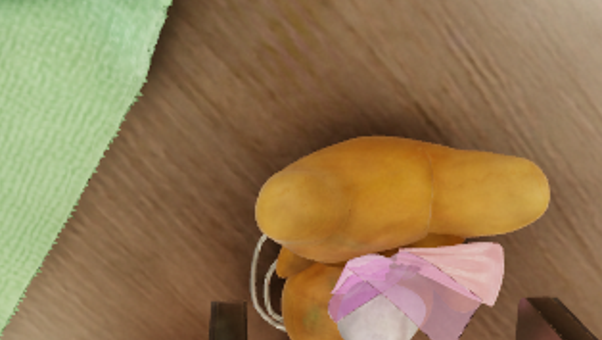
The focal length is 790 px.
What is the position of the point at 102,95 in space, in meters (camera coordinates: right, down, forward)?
(-0.046, -0.017, 0.181)

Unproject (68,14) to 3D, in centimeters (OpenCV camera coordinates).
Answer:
(-5.1, -3.4, 17.1)

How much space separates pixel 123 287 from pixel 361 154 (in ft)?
0.244

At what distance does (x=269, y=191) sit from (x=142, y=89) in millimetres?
49

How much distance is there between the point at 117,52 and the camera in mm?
175

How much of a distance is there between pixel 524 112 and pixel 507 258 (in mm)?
39

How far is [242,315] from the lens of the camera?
154mm

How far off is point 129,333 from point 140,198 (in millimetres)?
39

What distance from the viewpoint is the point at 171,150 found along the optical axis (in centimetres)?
18.9

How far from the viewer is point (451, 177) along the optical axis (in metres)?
0.168

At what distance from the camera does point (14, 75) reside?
0.178 metres

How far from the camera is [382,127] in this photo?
19.0cm

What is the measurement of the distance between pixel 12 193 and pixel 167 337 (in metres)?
0.056

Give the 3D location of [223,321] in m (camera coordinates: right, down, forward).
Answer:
(-0.015, 0.029, 0.151)

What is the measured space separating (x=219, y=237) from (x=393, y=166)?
5.4 centimetres

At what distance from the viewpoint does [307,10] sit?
0.179 metres

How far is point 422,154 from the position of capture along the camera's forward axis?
0.172 metres

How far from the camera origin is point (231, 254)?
7.86 inches
